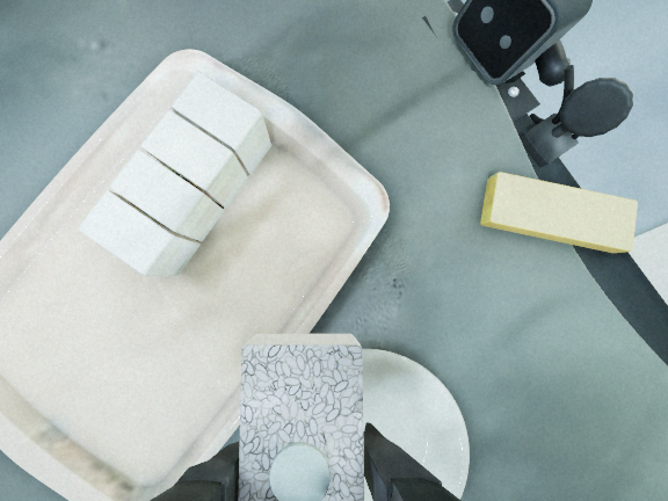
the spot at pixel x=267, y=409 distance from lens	3.7 in
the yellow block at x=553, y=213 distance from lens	7.0 in
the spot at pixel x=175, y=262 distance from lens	6.0 in
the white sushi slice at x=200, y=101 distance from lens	5.5 in
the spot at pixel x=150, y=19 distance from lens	7.3 in
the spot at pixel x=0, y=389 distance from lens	6.0 in
